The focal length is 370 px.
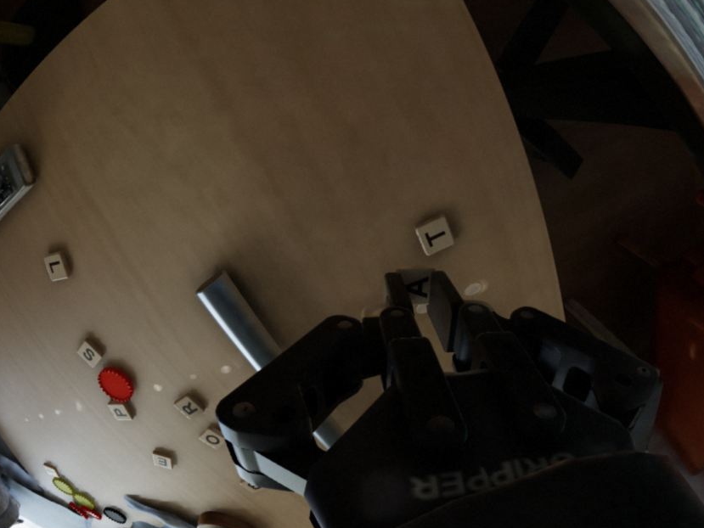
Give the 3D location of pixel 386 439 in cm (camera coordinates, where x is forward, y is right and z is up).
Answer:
(7.6, 0.8, -3.9)

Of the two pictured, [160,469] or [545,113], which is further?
[545,113]

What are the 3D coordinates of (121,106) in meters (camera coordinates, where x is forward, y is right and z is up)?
(0.168, -0.132, 0.091)

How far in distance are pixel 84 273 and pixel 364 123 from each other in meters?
0.205

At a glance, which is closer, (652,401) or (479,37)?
(479,37)

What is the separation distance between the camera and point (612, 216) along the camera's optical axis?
1.001 metres

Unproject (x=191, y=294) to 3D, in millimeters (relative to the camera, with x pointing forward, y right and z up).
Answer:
(213, -100, -18)

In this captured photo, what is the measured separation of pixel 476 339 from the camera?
10.6 centimetres

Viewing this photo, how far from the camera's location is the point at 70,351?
0.224 meters

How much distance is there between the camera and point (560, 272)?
1064mm

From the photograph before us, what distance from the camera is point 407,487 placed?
6.2cm

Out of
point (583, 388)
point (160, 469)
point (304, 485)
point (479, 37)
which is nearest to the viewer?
point (304, 485)

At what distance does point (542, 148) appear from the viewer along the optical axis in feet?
2.570

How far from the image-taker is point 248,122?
0.589 ft

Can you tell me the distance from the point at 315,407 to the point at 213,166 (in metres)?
0.142

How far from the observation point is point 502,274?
0.221 m

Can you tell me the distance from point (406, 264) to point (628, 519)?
0.190 metres

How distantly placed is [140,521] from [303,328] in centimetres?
36.9

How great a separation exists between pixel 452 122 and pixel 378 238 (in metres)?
0.078

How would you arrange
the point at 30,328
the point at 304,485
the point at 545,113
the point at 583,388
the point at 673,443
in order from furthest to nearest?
1. the point at 673,443
2. the point at 545,113
3. the point at 30,328
4. the point at 583,388
5. the point at 304,485

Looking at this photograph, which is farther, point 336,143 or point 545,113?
point 545,113

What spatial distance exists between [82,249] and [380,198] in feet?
0.640

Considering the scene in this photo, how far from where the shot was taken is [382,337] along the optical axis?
0.121 metres
